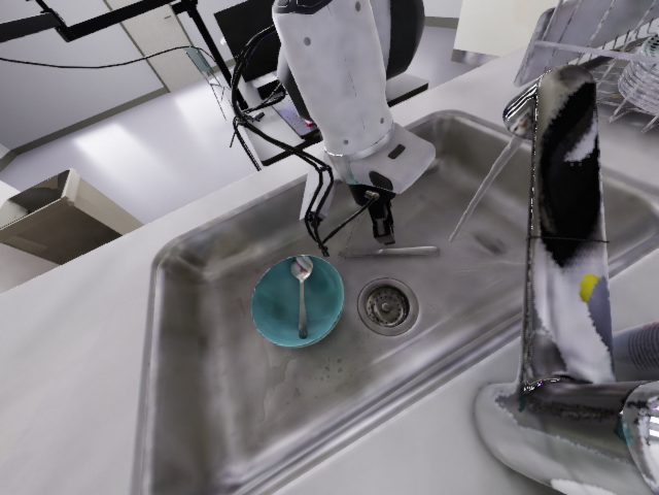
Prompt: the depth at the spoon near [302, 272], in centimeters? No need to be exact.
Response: ~42 centimeters.

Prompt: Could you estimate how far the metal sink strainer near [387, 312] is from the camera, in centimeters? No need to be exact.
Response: ~43 centimeters.

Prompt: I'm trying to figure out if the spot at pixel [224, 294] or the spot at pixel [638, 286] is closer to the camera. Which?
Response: The spot at pixel [638, 286].

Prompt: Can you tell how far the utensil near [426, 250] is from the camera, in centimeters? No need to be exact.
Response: ~45 centimeters.

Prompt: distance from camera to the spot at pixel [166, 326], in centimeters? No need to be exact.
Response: ~35 centimeters.

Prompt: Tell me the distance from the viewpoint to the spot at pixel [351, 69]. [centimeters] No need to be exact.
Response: ~18 centimeters.

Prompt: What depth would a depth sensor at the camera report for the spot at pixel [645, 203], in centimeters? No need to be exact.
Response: ~29 centimeters.

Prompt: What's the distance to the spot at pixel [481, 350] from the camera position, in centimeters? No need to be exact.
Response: ~23 centimeters.

